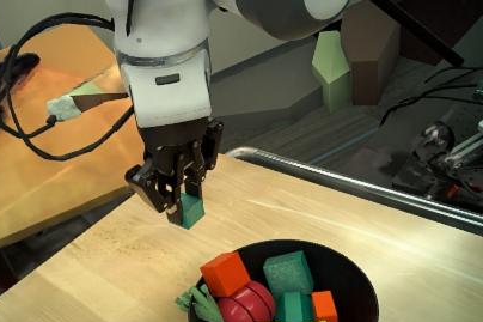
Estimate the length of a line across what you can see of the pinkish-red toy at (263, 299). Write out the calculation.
True size ≈ 3.8 cm
Edge pixels: (251, 281), (274, 314)
Size in pixels = sqrt((274 - 251)^2 + (314 - 281)^2) = 40 px
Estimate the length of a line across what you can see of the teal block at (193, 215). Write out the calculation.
True size ≈ 3.5 cm
Edge pixels: (193, 196), (193, 226)
Size in pixels = 226 - 196 = 30 px
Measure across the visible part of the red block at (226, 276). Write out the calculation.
True size ≈ 4.0 cm
Edge pixels: (216, 256), (234, 293)
Size in pixels = sqrt((234 - 216)^2 + (293 - 256)^2) = 41 px
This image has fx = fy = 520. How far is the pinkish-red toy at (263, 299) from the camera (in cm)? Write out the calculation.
Distance = focal length * true size / size in pixels = 520 * 3.8 / 40 = 49.4 cm
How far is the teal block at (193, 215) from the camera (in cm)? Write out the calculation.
Distance = focal length * true size / size in pixels = 520 * 3.5 / 30 = 60.7 cm
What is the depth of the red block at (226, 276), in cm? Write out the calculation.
Distance = focal length * true size / size in pixels = 520 * 4.0 / 41 = 50.7 cm
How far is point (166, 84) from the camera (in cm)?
43.8
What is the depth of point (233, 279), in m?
0.503
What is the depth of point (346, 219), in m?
0.639
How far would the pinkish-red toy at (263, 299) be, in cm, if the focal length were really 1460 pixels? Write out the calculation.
Distance = focal length * true size / size in pixels = 1460 * 3.8 / 40 = 138.7 cm
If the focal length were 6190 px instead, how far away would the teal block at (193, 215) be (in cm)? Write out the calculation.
Distance = focal length * true size / size in pixels = 6190 * 3.5 / 30 = 722.2 cm
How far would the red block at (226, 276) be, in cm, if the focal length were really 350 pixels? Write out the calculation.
Distance = focal length * true size / size in pixels = 350 * 4.0 / 41 = 34.1 cm
